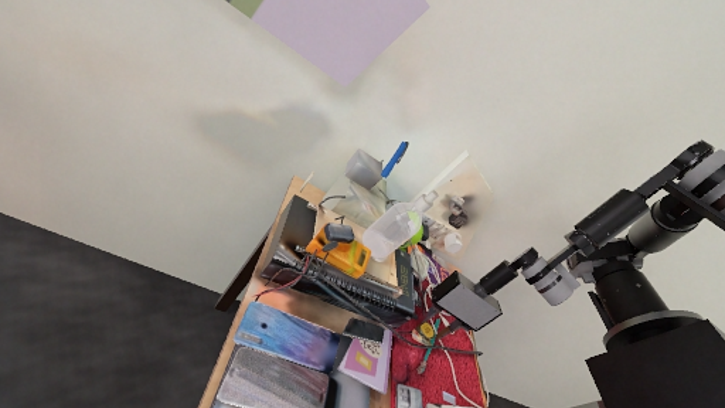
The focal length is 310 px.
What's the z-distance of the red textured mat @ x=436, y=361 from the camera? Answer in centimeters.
74.6
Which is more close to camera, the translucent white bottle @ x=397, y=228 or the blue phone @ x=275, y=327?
blue phone
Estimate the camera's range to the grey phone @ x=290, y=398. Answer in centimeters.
48.8
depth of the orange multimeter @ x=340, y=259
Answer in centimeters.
60.8
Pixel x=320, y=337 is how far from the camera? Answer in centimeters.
58.5
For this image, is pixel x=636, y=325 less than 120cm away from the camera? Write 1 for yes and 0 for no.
1
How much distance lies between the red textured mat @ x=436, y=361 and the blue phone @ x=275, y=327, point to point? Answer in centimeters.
42.9
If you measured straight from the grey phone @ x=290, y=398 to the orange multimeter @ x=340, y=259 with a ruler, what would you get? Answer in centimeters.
24.5
